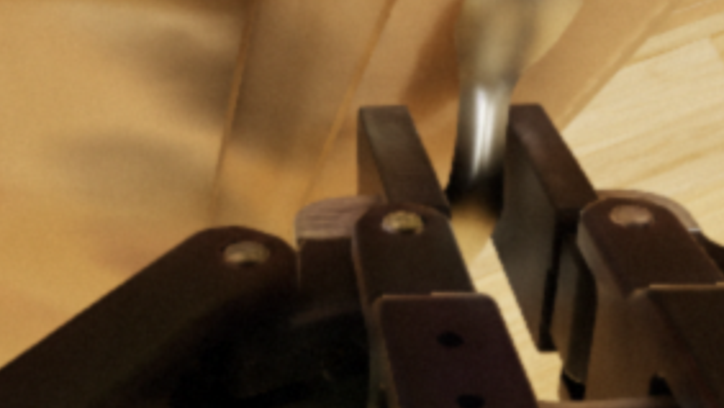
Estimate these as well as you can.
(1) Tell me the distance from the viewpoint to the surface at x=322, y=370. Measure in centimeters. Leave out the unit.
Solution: 12.8
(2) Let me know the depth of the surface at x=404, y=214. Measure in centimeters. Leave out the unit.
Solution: 13.0
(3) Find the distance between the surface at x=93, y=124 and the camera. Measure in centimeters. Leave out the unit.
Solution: 21.0
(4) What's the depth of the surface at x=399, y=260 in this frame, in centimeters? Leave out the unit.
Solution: 12.2
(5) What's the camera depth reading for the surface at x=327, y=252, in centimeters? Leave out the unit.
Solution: 13.5
